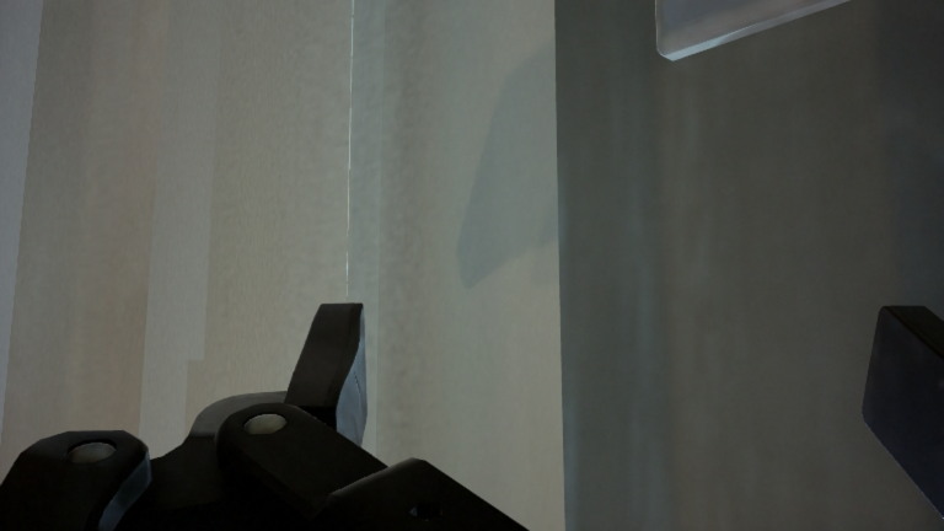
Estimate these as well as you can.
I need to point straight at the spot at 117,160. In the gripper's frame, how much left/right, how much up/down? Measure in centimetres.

11.1 to the left; 1.2 up

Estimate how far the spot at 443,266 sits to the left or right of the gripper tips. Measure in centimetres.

3.0 to the left

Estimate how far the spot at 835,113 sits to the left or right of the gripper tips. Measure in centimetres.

7.1 to the right

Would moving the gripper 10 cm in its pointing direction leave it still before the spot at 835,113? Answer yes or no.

No

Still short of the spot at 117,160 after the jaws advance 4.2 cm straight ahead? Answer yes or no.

Yes

